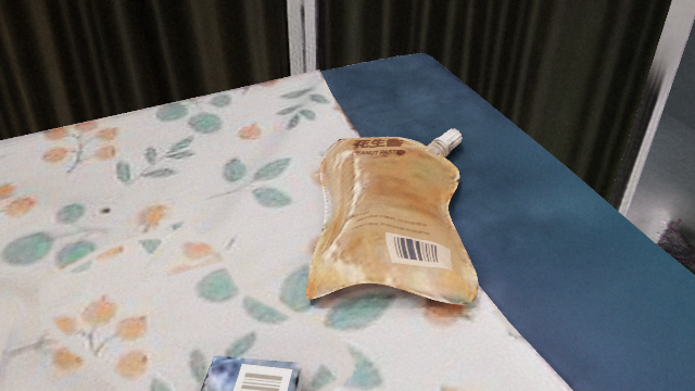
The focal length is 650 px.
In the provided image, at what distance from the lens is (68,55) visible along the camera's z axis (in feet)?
3.147

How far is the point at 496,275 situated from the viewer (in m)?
0.440

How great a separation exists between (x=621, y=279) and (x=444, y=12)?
545mm

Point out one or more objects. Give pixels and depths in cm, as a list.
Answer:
- brown spouted pouch (370,209): 45.2 cm

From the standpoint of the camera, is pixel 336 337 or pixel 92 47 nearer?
pixel 336 337

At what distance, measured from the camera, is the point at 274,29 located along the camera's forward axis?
3.387 feet

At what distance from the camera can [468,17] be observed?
2.855 feet

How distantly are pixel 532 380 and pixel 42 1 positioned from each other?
0.839 m

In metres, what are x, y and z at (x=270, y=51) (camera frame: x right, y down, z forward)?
(-0.124, -0.232, 1.054)

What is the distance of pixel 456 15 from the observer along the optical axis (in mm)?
877

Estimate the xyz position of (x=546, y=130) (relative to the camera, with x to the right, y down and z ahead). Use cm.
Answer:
(27.1, -8.8, 88.9)

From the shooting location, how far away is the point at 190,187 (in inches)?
20.34

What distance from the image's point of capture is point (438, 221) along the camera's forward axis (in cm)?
45.8

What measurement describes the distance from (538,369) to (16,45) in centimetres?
86.2

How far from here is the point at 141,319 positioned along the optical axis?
0.410m

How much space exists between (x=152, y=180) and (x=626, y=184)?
616 millimetres

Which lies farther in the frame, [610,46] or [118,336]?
[610,46]

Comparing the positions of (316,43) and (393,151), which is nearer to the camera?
(393,151)
